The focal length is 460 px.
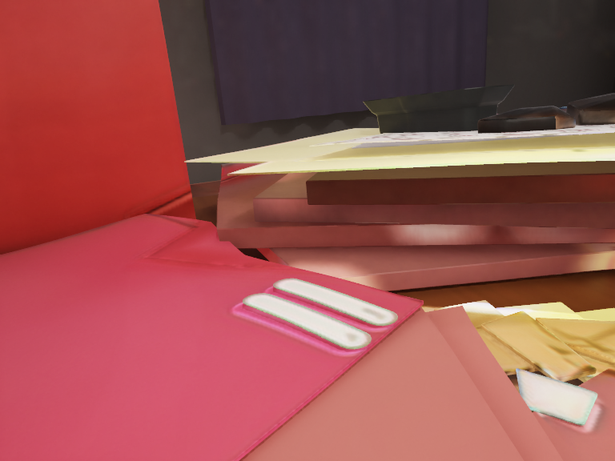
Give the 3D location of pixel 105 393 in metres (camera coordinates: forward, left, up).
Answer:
(0.150, 0.066, -0.053)

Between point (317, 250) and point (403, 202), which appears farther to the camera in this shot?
point (317, 250)

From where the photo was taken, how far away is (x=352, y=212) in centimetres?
26.7

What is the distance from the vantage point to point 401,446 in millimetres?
104

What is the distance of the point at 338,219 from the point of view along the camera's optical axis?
271 mm

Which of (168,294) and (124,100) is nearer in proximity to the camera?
(168,294)

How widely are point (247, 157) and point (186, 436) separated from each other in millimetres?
210

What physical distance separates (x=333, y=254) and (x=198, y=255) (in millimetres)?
79

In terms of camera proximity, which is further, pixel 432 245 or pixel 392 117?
pixel 392 117

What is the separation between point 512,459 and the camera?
9.0cm

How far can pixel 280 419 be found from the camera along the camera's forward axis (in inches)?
5.01

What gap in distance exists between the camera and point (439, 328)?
17.5 centimetres

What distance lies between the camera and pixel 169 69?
355 millimetres

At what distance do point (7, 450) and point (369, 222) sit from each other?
194mm

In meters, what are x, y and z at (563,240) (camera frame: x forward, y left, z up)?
(0.248, -0.138, -0.005)

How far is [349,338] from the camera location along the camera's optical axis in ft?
0.53

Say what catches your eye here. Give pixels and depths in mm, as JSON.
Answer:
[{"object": "white patterned sheet", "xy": [455, 138], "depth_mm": 218}]

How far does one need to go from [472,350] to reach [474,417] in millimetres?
46
